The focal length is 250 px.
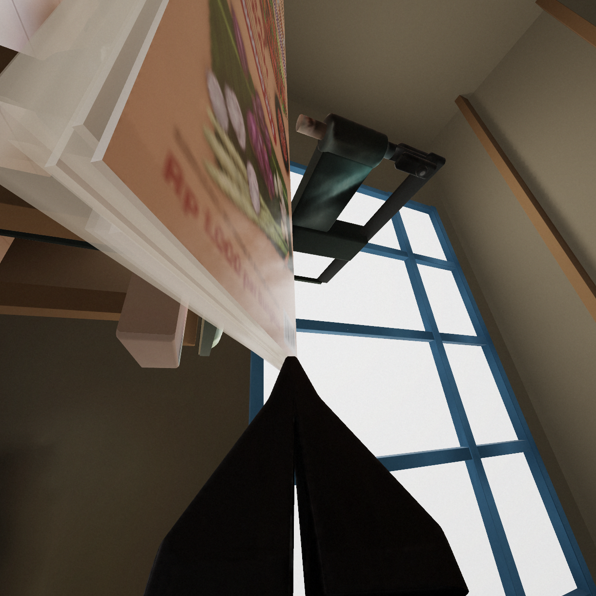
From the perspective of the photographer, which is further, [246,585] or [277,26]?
[277,26]

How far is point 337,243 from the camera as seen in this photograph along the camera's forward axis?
1.487 feet

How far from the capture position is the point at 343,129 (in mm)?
283

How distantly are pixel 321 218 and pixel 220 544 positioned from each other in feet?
1.32

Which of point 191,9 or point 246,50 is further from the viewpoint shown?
point 246,50

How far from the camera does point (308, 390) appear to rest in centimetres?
7.8

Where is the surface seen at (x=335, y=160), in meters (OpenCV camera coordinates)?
(0.047, -0.172, 0.311)

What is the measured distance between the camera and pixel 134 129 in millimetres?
28

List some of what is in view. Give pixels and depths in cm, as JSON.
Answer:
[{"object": "dark green metal press", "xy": [337, 158], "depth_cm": 30.9}, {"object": "food menu card", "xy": [154, 95], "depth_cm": 3.2}]

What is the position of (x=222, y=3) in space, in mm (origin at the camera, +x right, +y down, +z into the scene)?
(-20, -78, 65)

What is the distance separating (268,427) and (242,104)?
0.09 m

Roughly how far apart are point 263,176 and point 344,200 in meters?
0.30

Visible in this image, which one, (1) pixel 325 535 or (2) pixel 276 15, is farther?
(2) pixel 276 15

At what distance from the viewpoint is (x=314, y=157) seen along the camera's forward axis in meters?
0.33

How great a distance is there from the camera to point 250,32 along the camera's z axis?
3.84 inches

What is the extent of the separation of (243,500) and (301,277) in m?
0.56

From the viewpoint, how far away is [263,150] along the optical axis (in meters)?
0.10

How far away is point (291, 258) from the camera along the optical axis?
15.4 centimetres
